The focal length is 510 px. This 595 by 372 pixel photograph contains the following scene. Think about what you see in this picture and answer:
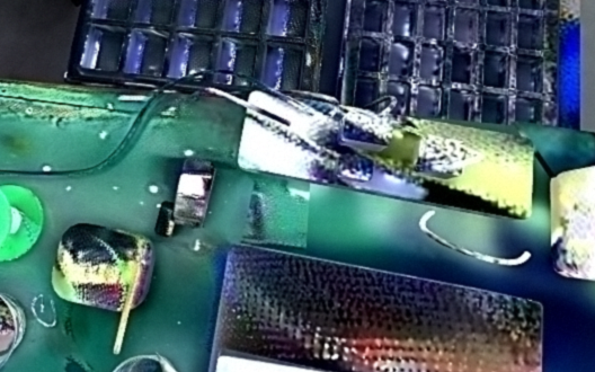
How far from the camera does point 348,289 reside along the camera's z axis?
44.5cm

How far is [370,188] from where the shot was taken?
0.523 metres

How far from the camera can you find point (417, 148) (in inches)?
20.39

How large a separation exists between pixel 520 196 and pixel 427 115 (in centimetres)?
22.2

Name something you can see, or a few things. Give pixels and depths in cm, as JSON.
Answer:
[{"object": "rounded mesh-textured box", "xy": [87, 258], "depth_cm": 48.5}, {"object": "green spool", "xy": [14, 215], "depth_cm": 48.8}]

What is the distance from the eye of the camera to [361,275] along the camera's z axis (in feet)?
1.468

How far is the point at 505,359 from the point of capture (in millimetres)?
455

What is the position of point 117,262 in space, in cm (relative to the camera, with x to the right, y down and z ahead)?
(-17.5, 7.0, 48.8)

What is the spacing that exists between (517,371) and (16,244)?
1.497ft

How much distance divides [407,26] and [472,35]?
8.7cm

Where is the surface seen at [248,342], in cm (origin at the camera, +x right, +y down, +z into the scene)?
(-4.4, 11.8, 43.2)

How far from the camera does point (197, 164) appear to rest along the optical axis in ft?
1.689

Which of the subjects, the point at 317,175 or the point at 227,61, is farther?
the point at 227,61

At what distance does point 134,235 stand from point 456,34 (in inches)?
20.70

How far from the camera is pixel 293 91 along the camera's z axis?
54.5 centimetres

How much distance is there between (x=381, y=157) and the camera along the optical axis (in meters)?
0.527

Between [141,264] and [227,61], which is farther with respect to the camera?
[227,61]
